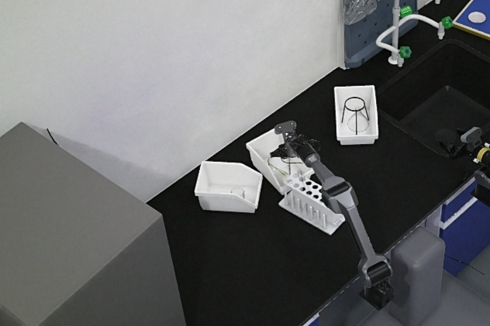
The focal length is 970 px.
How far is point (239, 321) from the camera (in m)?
3.20
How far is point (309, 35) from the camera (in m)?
3.81
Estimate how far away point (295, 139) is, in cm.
332.8
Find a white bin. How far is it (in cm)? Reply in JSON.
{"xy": [215, 185], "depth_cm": 361.9}
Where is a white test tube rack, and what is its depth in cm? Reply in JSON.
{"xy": [324, 221], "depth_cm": 342.3}
